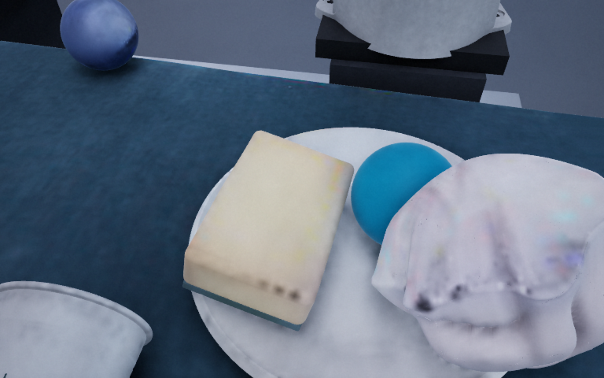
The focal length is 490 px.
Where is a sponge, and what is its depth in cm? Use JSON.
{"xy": [292, 190], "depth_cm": 28.2}
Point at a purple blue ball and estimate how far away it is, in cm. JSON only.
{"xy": [113, 34], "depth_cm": 40.2}
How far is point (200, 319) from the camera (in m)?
0.27
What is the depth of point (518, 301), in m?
0.19
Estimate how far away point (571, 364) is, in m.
0.26
